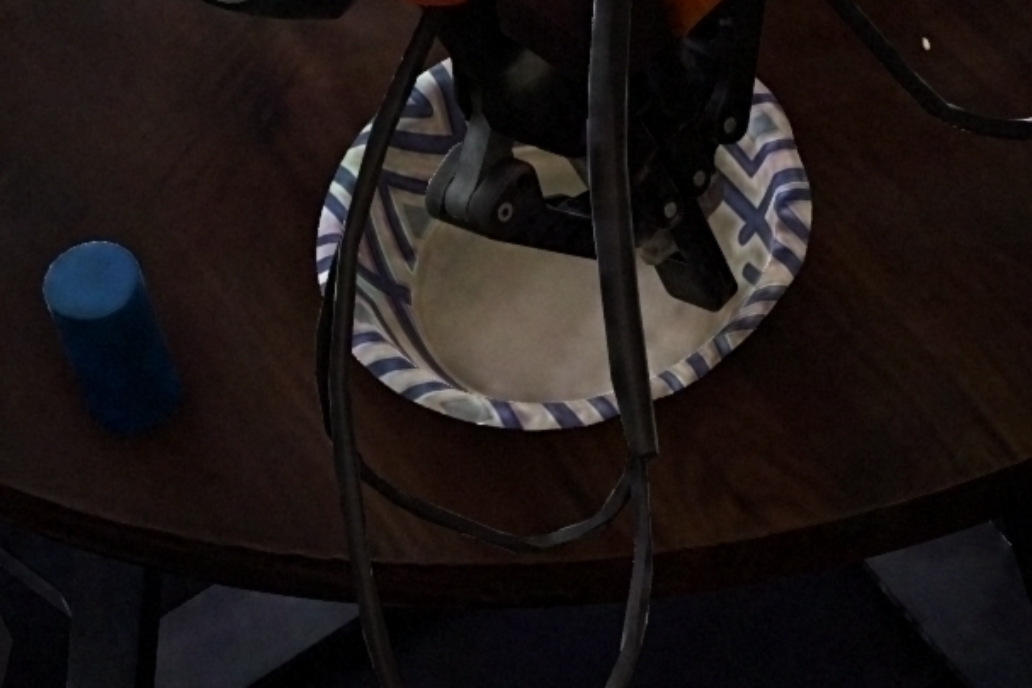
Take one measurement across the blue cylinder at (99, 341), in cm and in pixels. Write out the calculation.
Physical span ≈ 2.9 cm
Opposite edges: (66, 354), (157, 320)
Span in pixels = √((157 - 66)² + (354 - 320)²) = 97 px
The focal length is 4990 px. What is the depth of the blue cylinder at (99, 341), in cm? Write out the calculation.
Depth = focal length × physical span / span in pixels = 4990 × 2.9 / 97 = 149.2 cm
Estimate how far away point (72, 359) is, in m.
1.48
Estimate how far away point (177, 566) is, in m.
1.50
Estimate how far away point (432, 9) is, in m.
1.16
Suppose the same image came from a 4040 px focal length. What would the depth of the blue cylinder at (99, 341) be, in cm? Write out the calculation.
Depth = focal length × physical span / span in pixels = 4040 × 2.9 / 97 = 120.8 cm
